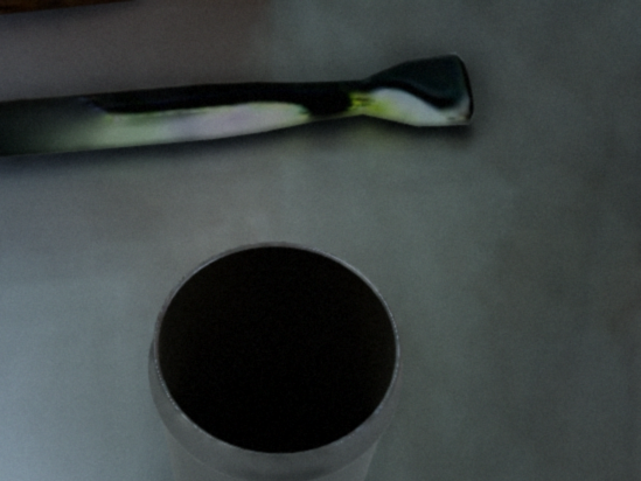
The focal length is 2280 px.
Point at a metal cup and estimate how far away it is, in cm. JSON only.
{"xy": [248, 394], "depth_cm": 56.5}
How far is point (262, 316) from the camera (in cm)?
54.0
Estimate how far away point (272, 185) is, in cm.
62.0
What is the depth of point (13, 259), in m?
0.605
